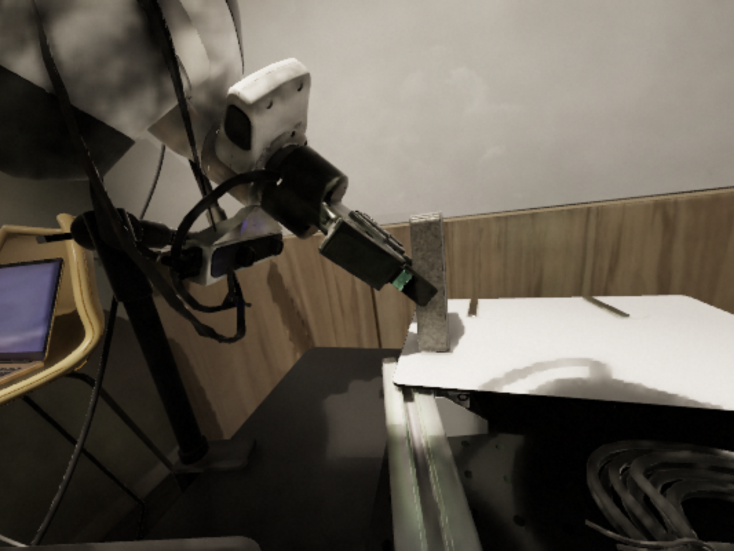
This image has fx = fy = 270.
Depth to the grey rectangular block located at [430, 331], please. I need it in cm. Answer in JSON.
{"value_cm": 25.2}
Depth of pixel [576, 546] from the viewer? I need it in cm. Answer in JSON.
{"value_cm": 15.1}
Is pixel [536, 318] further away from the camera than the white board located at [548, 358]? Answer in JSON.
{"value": true}
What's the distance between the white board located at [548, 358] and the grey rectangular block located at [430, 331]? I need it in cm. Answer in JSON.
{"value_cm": 9.8}
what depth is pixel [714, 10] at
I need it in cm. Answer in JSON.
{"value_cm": 37.9}
